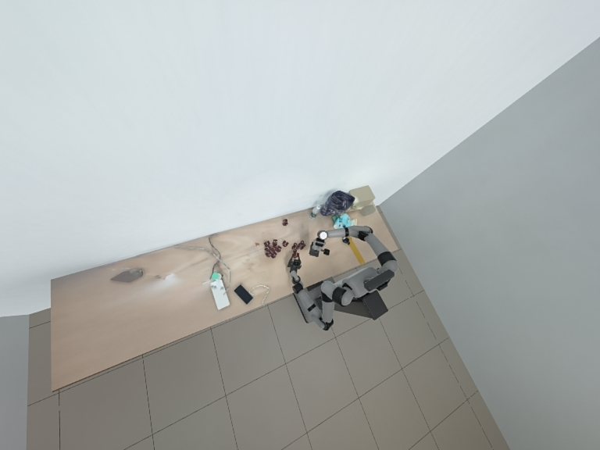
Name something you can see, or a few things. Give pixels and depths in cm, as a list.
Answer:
- dark blue patterned bag [339,199]: 168.9 cm
- white power strip [219,296]: 134.2 cm

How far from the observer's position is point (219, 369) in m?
1.799

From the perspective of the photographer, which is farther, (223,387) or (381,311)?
(223,387)

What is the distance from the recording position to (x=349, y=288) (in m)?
1.056

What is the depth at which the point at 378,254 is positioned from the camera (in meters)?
1.100

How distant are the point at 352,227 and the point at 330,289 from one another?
42.0 cm

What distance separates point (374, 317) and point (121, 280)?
5.444 feet

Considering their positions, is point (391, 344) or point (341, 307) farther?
point (391, 344)

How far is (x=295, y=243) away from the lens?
5.187 ft

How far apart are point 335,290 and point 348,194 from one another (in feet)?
2.792

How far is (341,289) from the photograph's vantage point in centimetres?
105.7

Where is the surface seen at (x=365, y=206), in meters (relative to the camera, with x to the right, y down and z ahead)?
(0.617, -0.174, 1.753)

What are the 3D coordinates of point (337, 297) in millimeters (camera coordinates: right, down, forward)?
(211, 402, 1031)

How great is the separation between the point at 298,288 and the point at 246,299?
1.346 ft

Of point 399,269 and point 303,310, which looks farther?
point 399,269

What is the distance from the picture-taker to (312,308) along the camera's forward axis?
125.8 cm

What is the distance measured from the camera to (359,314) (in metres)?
1.182

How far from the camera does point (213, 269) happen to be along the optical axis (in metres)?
1.411
